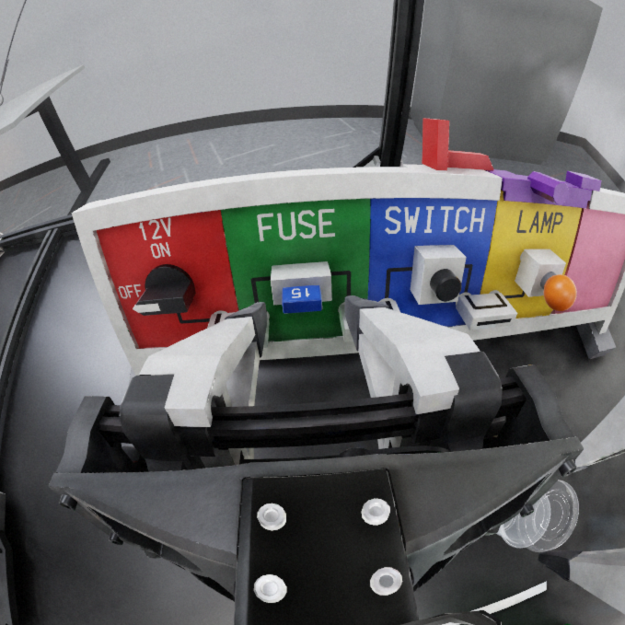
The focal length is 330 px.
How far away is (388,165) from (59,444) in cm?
42.0

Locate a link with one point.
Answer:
(475,315)

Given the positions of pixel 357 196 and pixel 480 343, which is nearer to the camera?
pixel 357 196

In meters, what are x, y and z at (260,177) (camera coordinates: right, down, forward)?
(-0.027, -0.069, 0.155)

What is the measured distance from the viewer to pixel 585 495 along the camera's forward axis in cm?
17.9

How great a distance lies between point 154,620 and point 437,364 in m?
0.27

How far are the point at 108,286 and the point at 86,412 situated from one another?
0.404 ft

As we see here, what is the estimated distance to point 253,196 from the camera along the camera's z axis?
6.16 inches

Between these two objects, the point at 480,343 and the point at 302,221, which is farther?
the point at 480,343

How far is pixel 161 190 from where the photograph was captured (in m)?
0.16

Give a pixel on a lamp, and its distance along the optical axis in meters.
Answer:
[544, 266], 0.169 meters

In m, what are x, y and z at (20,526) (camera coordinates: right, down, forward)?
(-0.264, 0.199, 0.166)

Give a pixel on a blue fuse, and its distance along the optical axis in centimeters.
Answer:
(305, 297), 16.3 centimeters

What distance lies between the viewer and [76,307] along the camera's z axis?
0.938 feet

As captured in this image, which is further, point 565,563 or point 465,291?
point 465,291

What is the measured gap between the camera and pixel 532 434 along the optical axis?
0.08 m

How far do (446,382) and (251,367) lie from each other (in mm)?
82

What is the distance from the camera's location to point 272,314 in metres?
0.20

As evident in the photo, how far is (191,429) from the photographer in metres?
0.08

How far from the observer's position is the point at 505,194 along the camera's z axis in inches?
6.31
